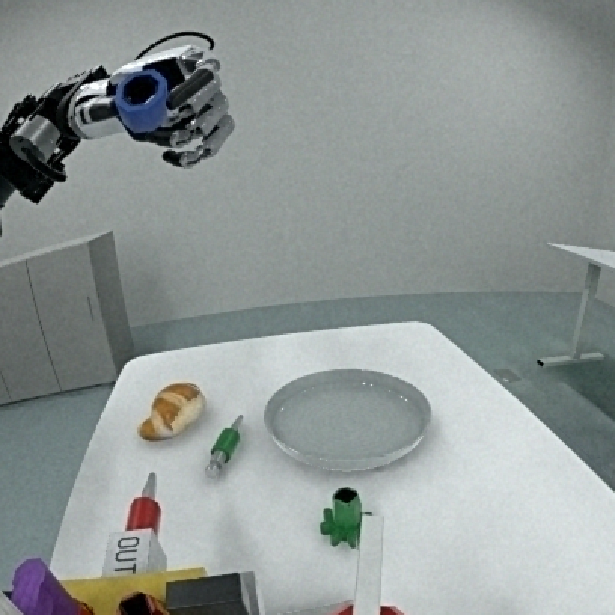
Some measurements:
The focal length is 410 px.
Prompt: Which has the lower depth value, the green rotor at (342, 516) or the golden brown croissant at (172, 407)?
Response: The green rotor.

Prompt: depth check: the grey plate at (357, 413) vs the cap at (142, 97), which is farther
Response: The grey plate.

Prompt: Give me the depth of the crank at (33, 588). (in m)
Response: Approximately 0.112 m.

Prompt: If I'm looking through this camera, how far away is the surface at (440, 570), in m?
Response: Approximately 0.251 m.

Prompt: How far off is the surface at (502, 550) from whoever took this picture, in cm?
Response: Approximately 25.9 cm.

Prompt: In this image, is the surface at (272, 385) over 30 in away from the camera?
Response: Nope.

